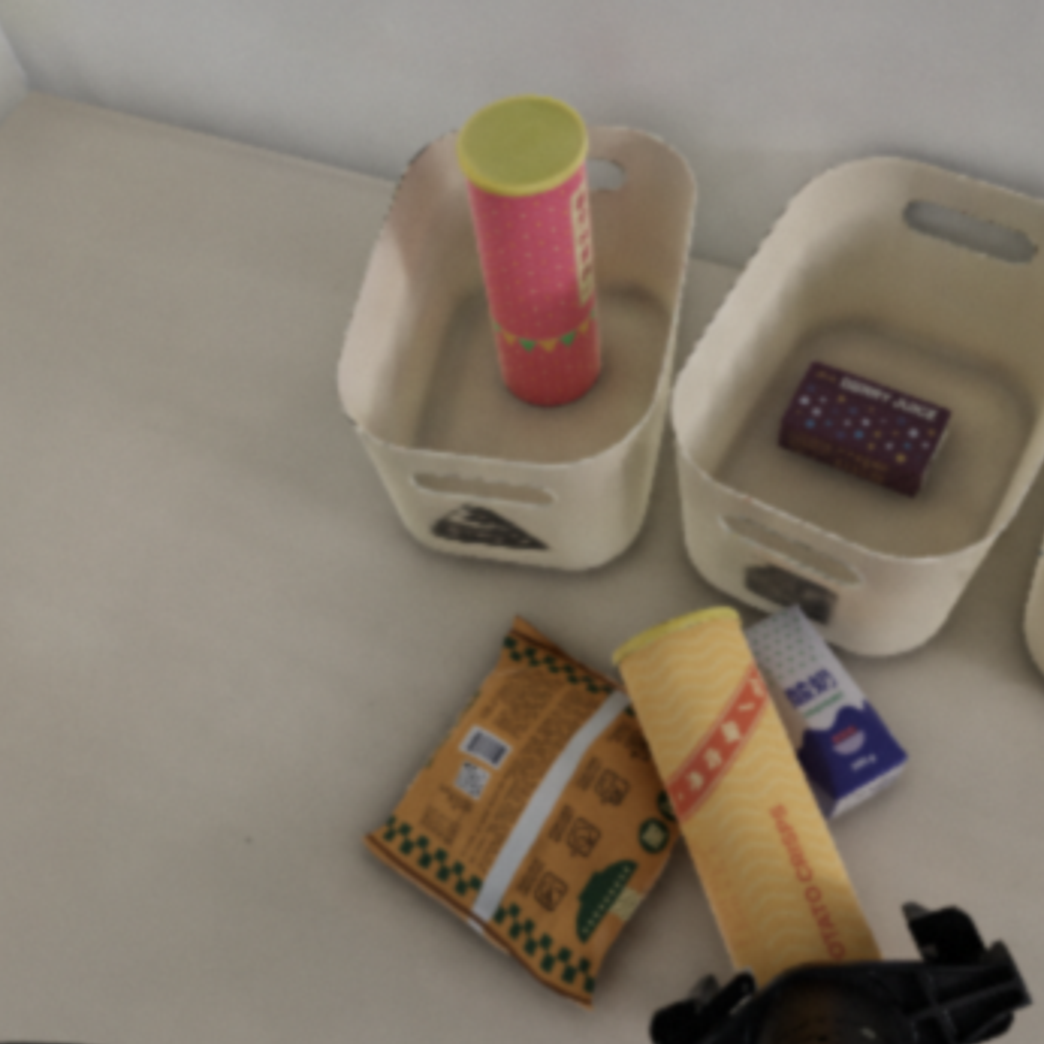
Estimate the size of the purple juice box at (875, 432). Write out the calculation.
Actual size ≈ 8.8 cm
Edge pixels: (791, 400), (934, 455)
Size in the image = √((934 − 791)² + (455 − 400)²) = 153 px
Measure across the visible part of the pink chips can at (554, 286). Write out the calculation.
Actual size ≈ 6.3 cm
Edge pixels: (489, 296), (594, 280)
Size in the image = √((594 − 489)² + (296 − 280)²) = 106 px
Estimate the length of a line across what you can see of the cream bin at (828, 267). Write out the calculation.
Actual size ≈ 26.8 cm
Edge pixels: (764, 609), (978, 181)
Size in the image = √((978 − 764)² + (609 − 181)²) = 479 px
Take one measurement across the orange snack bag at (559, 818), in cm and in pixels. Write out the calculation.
Actual size ≈ 13.2 cm
Edge pixels: (443, 738), (652, 883)
Size in the image = √((652 − 443)² + (883 − 738)²) = 254 px
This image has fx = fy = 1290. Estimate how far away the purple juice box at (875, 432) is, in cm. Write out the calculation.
Distance = focal length × actual size ÷ size in the image = 1290 × 8.8 ÷ 153 = 74.2 cm
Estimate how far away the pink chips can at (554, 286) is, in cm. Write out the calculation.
Distance = focal length × actual size ÷ size in the image = 1290 × 6.3 ÷ 106 = 76.7 cm
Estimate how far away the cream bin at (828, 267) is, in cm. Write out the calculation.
Distance = focal length × actual size ÷ size in the image = 1290 × 26.8 ÷ 479 = 72.2 cm
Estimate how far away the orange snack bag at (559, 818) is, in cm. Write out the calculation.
Distance = focal length × actual size ÷ size in the image = 1290 × 13.2 ÷ 254 = 67.0 cm
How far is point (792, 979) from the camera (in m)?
0.530
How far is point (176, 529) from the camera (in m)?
0.840
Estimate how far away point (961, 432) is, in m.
0.791
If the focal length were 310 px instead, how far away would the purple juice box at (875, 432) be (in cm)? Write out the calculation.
Distance = focal length × actual size ÷ size in the image = 310 × 8.8 ÷ 153 = 17.8 cm
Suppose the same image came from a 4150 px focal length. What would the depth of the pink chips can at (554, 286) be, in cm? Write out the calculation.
Distance = focal length × actual size ÷ size in the image = 4150 × 6.3 ÷ 106 = 246.7 cm
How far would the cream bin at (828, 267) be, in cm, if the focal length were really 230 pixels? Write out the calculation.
Distance = focal length × actual size ÷ size in the image = 230 × 26.8 ÷ 479 = 12.9 cm
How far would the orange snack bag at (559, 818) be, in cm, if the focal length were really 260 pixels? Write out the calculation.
Distance = focal length × actual size ÷ size in the image = 260 × 13.2 ÷ 254 = 13.5 cm
